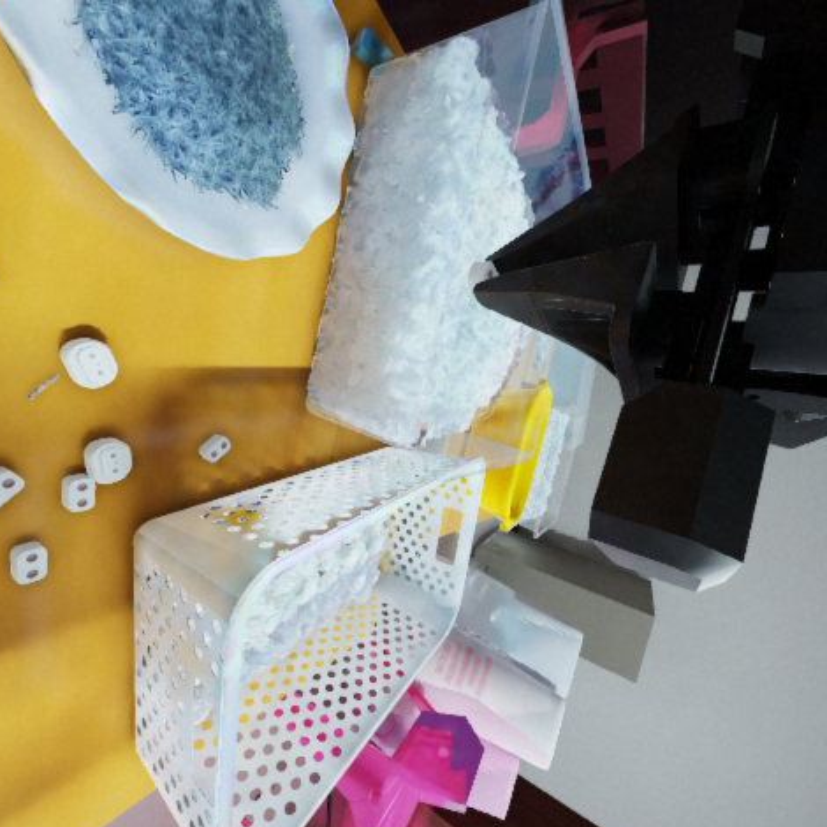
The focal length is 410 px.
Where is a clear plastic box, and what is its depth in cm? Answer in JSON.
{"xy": [382, 347], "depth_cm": 28.7}
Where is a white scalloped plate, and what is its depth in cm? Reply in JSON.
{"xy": [36, 37], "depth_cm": 14.8}
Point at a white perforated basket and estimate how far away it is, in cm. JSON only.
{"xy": [196, 549], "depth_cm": 20.8}
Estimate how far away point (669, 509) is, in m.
0.082
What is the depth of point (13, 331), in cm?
17.3
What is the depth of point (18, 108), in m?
0.160
